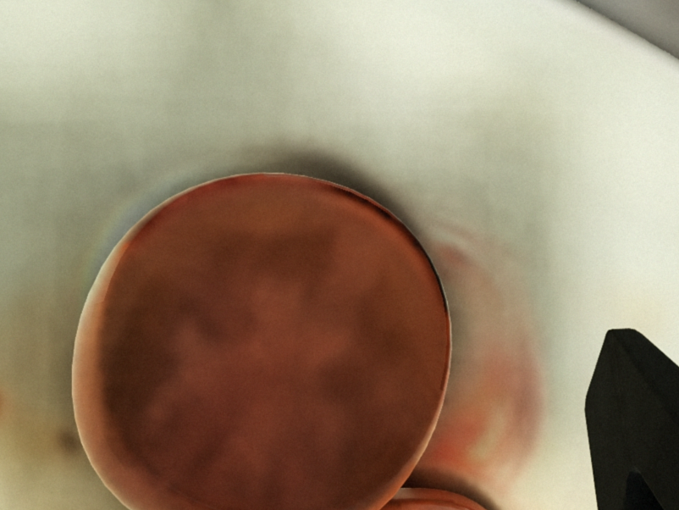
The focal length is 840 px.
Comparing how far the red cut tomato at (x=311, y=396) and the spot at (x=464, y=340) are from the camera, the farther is the spot at (x=464, y=340).
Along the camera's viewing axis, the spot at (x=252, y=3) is 16.7 centimeters out.
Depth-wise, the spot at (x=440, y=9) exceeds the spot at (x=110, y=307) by 3.8 centimeters.
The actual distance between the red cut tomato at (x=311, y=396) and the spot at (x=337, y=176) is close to 5.2 centimeters.
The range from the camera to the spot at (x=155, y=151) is 16.8 centimeters.
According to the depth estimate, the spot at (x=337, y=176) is 16.8 centimeters from the camera.
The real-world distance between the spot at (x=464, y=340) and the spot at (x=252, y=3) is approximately 7.9 centimeters.
